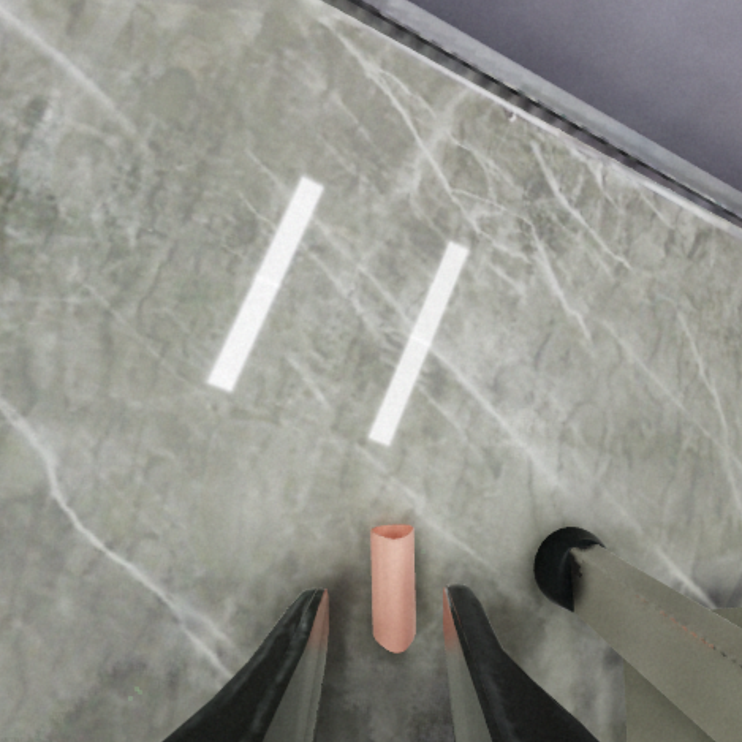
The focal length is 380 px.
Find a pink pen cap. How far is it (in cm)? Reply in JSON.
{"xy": [401, 590], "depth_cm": 10.3}
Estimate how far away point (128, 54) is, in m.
0.11
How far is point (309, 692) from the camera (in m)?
0.07
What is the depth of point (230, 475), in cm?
10.9
